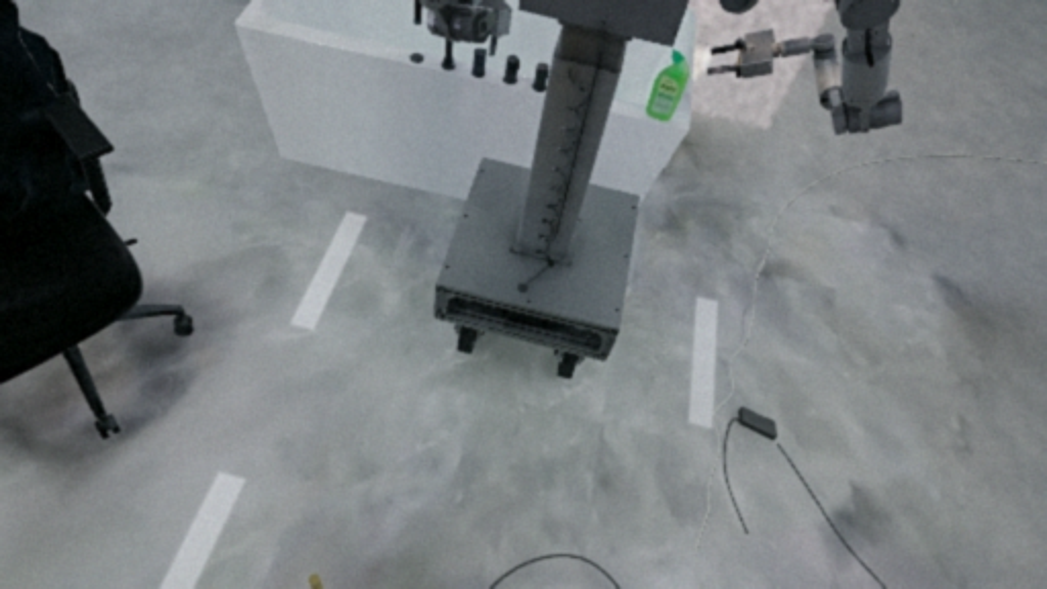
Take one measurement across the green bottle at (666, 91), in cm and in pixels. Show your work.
Real size ≈ 18.5 cm
Edges: (658, 118), (676, 63)
Size in pixels = √((676 − 658)² + (118 − 63)²) = 58 px
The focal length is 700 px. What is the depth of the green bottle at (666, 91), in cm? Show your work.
Depth = focal length × real size ÷ size in pixels = 700 × 18.5 ÷ 58 = 223.3 cm
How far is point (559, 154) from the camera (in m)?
1.71
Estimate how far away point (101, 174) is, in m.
1.80
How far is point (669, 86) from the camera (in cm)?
213.2
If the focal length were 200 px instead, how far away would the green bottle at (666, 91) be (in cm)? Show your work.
Depth = focal length × real size ÷ size in pixels = 200 × 18.5 ÷ 58 = 63.8 cm
